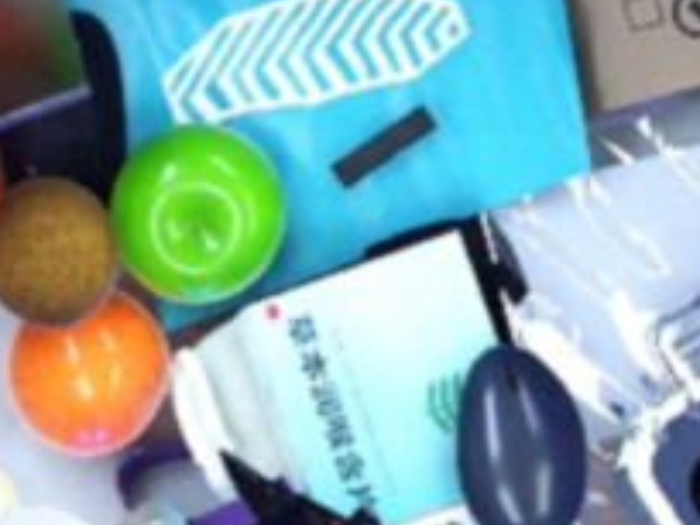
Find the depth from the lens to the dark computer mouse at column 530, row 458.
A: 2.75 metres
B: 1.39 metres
A
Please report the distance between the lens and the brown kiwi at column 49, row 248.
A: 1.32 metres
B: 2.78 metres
B
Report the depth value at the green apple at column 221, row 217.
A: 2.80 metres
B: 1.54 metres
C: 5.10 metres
A
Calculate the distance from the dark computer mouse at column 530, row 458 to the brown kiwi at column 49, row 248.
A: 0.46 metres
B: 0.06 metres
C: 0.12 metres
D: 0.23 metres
D
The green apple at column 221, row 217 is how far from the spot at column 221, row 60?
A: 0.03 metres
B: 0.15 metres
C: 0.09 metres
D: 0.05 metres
C
